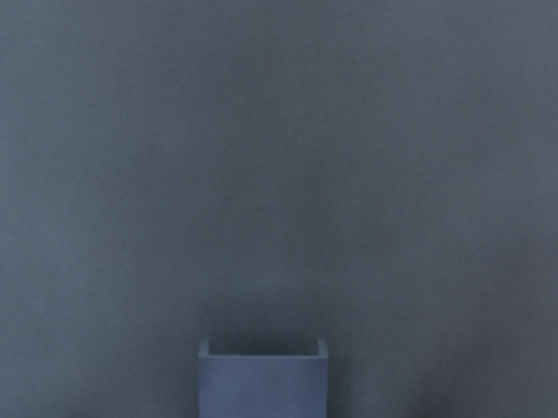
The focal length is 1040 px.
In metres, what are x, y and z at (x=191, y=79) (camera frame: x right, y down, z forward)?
(-0.008, -0.012, 0.101)

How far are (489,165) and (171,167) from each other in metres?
0.03

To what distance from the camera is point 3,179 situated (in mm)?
104

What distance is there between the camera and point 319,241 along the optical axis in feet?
0.35

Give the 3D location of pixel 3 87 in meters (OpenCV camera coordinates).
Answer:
(-0.027, -0.012, 0.101)

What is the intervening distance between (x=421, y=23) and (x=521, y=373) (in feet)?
0.13

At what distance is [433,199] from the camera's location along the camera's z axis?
105 millimetres

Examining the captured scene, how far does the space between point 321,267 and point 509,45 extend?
0.03 m

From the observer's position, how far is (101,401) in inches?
4.36

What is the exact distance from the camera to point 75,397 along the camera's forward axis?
0.363 ft

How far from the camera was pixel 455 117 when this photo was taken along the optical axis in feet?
0.34

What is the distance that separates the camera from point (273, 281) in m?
0.11

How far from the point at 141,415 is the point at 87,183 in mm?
26

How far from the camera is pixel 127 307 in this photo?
10.8 centimetres

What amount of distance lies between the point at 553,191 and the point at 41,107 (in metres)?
0.05

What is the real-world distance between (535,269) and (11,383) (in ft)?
0.18

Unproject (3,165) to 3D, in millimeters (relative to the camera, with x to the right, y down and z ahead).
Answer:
(-27, -4, 103)

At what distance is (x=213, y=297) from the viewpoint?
0.11 meters
